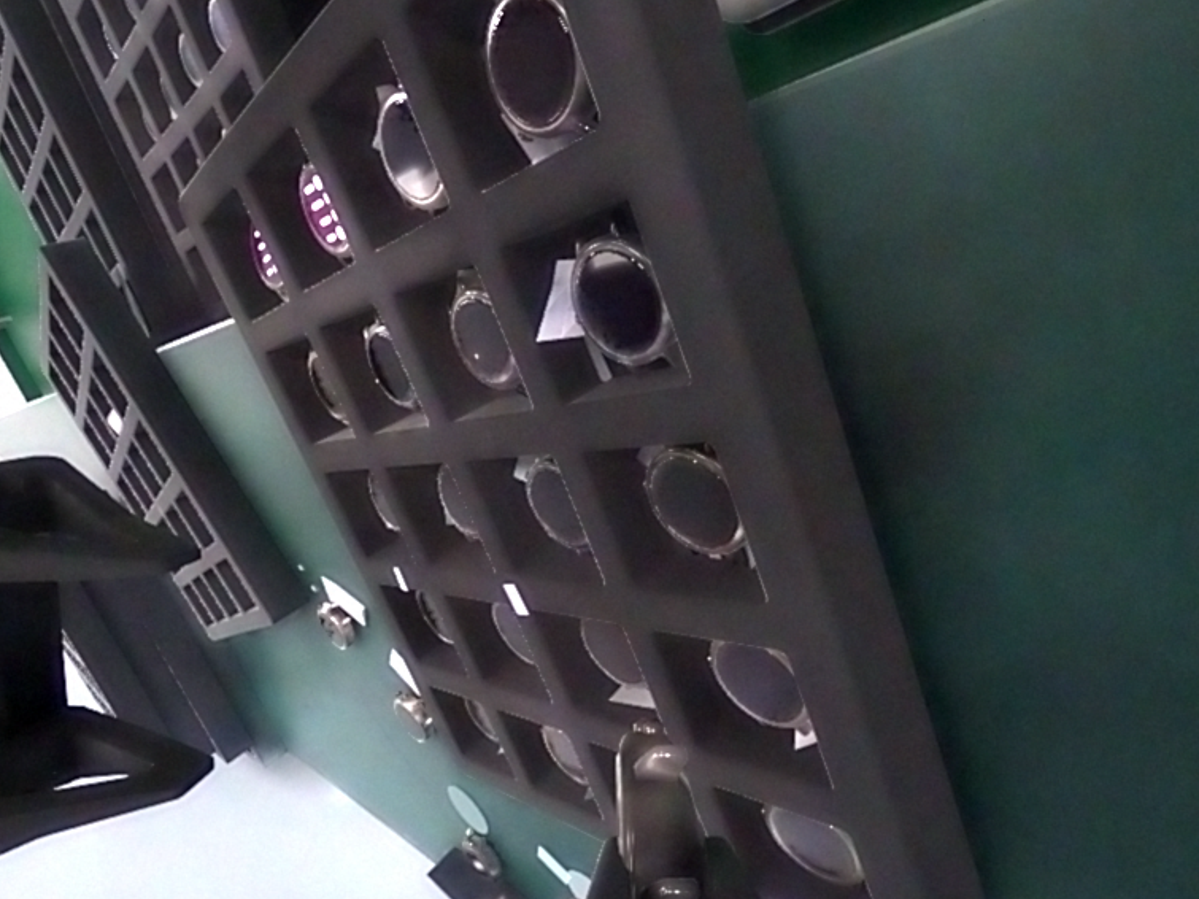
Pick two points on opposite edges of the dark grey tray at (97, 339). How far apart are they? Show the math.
True size ≈ 37.2 cm
Opposite edges: (38, 261), (265, 627)
Size in pixels = √((265 − 38)² + (627 − 261)²) = 431 px
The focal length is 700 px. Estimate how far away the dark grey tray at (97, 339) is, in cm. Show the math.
Distance = focal length × true size ÷ size in pixels = 700 × 37.2 ÷ 431 = 60.4 cm
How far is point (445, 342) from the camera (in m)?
0.28
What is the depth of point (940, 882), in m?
0.23
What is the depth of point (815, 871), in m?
0.27
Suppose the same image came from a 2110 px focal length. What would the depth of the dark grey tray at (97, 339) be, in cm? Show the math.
Distance = focal length × true size ÷ size in pixels = 2110 × 37.2 ÷ 431 = 182.1 cm
